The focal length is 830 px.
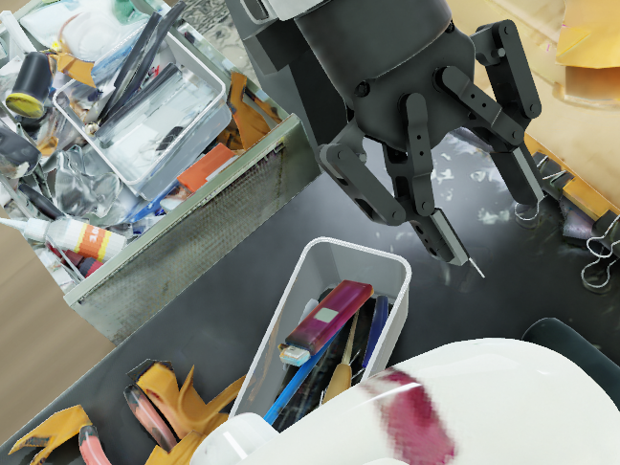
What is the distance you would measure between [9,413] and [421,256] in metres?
1.148

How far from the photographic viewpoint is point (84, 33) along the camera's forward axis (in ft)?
3.251

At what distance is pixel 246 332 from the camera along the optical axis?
63.0cm

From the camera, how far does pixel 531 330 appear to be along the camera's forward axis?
55.2 cm

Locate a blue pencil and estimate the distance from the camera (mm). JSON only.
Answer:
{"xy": [301, 376], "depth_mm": 557}

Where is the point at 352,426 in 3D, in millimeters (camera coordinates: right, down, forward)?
(17, 77, 328)

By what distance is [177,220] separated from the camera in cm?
83.0

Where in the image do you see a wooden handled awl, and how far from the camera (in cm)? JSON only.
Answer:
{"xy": [340, 385], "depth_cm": 56.4}

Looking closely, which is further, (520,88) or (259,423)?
(520,88)

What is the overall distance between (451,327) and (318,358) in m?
0.101

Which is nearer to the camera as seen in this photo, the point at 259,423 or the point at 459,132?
the point at 259,423

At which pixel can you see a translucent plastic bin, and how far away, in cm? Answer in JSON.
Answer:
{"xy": [183, 145], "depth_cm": 92.1}

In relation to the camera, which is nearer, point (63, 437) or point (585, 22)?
point (63, 437)

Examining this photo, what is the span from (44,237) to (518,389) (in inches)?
25.96

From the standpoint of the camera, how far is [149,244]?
0.826m

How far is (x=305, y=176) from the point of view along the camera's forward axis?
927mm

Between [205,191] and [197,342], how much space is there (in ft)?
0.789

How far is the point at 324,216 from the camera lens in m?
0.664

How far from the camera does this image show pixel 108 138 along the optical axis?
0.979m

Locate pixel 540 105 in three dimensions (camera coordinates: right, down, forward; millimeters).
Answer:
(134, -74, 495)
